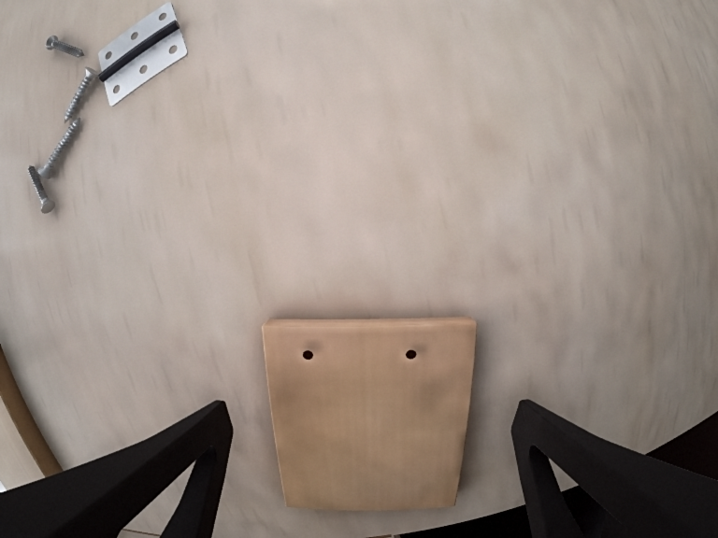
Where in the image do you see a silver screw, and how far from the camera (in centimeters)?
[87, 78], 10.2 centimeters

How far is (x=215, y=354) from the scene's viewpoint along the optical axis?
0.397ft

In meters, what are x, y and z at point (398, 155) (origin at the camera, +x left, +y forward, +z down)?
(-0.012, 0.109, -0.036)

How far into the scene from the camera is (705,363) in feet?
0.382

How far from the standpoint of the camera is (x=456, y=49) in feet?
0.338

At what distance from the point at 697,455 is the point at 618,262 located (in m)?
1.014

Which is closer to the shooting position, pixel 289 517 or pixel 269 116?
pixel 269 116

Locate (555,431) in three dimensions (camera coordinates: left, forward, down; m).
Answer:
(-0.049, 0.075, 0.040)

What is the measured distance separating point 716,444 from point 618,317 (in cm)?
93.1

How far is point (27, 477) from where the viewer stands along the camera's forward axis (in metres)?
0.125

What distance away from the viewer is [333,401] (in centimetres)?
11.3

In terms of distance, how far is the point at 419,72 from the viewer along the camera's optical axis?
0.105m

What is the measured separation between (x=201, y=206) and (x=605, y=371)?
0.538ft

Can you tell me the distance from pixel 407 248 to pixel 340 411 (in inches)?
2.27

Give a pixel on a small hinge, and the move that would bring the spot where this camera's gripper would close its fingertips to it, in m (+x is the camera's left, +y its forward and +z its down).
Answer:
(129,77), offset (0.092, 0.004, -0.119)

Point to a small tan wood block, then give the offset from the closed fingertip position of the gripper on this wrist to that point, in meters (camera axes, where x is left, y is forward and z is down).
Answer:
(407,402), offset (-0.012, 0.011, -0.003)

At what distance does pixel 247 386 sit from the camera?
12.2 centimetres

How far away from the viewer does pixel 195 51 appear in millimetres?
105

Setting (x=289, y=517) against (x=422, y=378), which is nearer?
(x=422, y=378)
